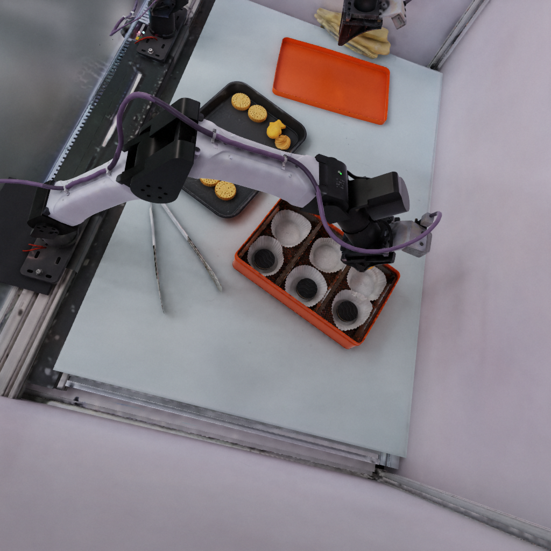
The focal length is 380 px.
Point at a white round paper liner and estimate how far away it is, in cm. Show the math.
Pixel: (364, 305)
Edge pixels: (337, 326), (361, 294)
Apparent span = sqrt((361 - 337)^2 + (326 - 294)^2) = 40 px
Real span: about 9.2 cm
Depth = focal length * real span / apparent span = 380 * 9.2 / 40 = 87.4 cm
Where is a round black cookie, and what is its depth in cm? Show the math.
Pixel: (304, 290)
Edge pixels: (299, 281), (314, 296)
Apparent span = sqrt((314 - 299)^2 + (296 - 281)^2) = 21 px
Real span: about 4.6 cm
Depth = focal length * real span / apparent span = 380 * 4.6 / 21 = 83.2 cm
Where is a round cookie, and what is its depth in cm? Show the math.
Pixel: (224, 193)
Edge pixels: (214, 188), (235, 193)
Apparent span = sqrt((235 - 214)^2 + (193 - 188)^2) = 22 px
Real span: about 4.8 cm
Depth = focal length * real span / apparent span = 380 * 4.8 / 22 = 82.9 cm
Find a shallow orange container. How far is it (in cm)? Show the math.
Pixel: (333, 84)
Edge pixels: (276, 64), (388, 97)
Apparent span = sqrt((388 - 276)^2 + (97 - 64)^2) = 117 px
Real span: about 33.0 cm
Depth = focal length * real span / apparent span = 380 * 33.0 / 117 = 107.2 cm
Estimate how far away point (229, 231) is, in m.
0.85
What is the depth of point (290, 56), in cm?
105.9
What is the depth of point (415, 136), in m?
1.06
